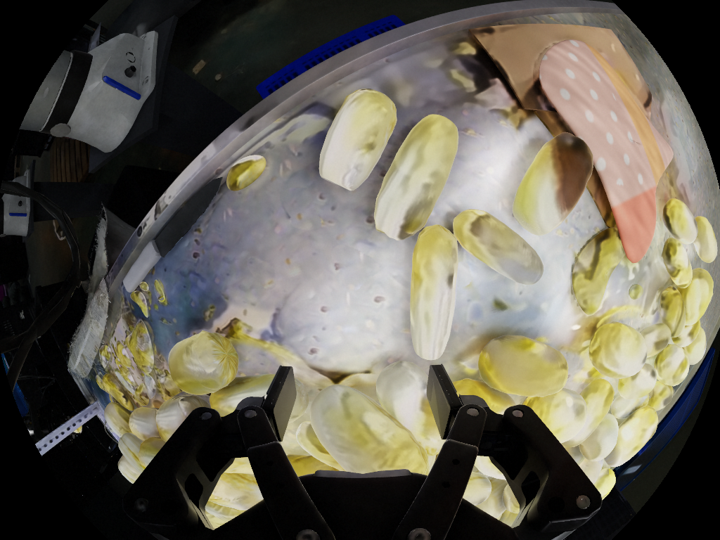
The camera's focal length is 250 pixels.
how far away is the napa cabbage near (613, 339) from the leaf scrap near (246, 170)
Give it in mm. Return JSON.
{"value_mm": 482}
Give the 3D distance separating point (512, 271) and the knife near (156, 248). Give it in mm. Return JSON.
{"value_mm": 408}
what's the real distance point (427, 281) to point (388, 373)
Give it in mm. Return JSON.
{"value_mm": 101}
